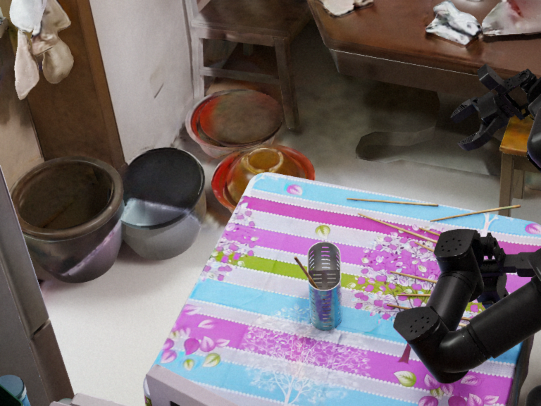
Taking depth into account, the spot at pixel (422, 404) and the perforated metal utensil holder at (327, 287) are 0.35 m apart.
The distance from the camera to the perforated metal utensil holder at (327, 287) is 2.69 m.
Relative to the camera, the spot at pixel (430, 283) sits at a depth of 2.77 m.
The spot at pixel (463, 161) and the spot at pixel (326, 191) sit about 1.12 m from each other.
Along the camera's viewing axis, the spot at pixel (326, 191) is 3.03 m out.
